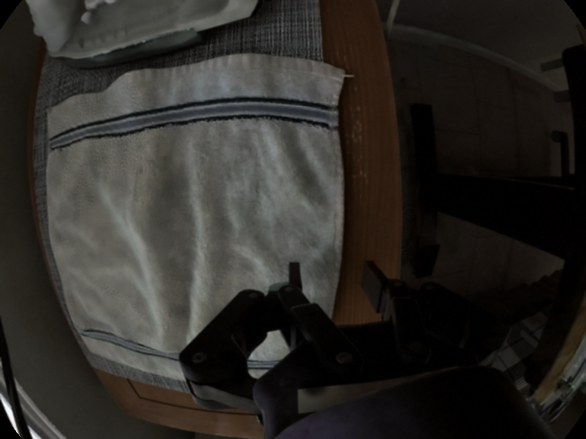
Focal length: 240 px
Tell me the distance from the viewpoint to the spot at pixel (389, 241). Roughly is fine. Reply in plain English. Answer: Relative to the camera, the spot at pixel (389, 241) sits at a depth of 7 in.
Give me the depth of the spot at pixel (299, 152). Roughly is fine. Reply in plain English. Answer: Seen from the camera, the spot at pixel (299, 152) lies at a depth of 6 in.
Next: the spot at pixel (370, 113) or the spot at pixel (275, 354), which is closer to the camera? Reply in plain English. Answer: Looking at the spot at pixel (370, 113) and the spot at pixel (275, 354), what sits nearer the lens is the spot at pixel (370, 113).
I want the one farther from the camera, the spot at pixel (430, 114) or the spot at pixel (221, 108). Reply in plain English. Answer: In this photo, of the spot at pixel (430, 114) and the spot at pixel (221, 108), the more distant one is the spot at pixel (430, 114).
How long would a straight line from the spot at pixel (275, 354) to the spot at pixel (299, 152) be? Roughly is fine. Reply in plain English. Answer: The Euclidean distance from the spot at pixel (275, 354) to the spot at pixel (299, 152) measures 7 in.
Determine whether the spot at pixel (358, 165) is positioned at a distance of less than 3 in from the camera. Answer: No.
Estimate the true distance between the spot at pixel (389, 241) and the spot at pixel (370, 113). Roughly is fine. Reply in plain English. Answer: The distance of the spot at pixel (389, 241) from the spot at pixel (370, 113) is about 4 in.
